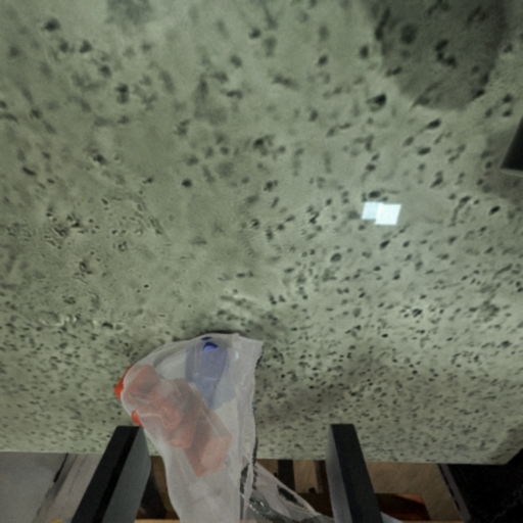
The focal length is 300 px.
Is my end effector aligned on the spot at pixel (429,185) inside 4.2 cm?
No.

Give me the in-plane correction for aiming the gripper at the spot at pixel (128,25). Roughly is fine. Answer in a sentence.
To line the gripper up with the spot at pixel (128,25), it should move 3 cm left and 12 cm up.

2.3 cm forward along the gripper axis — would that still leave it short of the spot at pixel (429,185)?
Yes.

